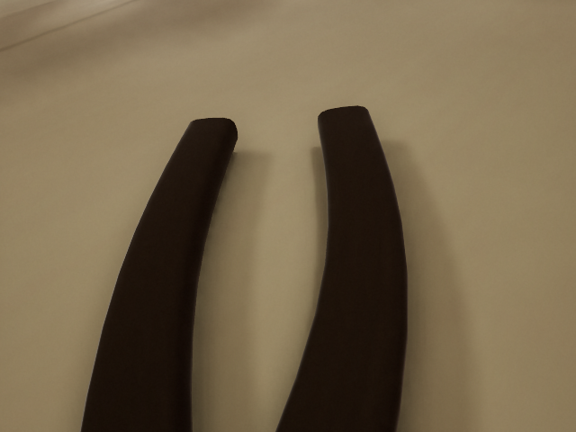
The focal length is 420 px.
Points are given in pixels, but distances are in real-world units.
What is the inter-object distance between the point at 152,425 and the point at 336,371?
0.100 feet

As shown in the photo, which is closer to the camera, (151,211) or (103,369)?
(103,369)

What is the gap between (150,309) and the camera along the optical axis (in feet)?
0.277

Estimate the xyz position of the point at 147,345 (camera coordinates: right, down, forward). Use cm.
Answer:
(-2.6, 2.4, 7.8)

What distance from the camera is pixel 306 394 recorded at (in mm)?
67

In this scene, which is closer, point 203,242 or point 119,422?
point 119,422

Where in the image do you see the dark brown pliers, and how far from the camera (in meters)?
(344, 359), 0.071 meters

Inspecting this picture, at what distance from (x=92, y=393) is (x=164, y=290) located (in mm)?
23

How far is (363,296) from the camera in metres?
0.080

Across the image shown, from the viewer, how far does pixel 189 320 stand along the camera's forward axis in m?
0.087

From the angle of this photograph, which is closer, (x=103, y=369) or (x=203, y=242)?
(x=103, y=369)

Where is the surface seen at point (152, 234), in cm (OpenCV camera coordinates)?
(-3.3, 0.4, 10.3)

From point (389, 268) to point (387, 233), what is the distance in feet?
0.034

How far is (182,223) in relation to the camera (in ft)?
0.343

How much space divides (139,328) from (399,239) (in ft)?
0.186

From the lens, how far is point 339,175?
0.368ft

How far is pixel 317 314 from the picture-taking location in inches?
3.17

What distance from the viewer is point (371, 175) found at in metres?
0.110
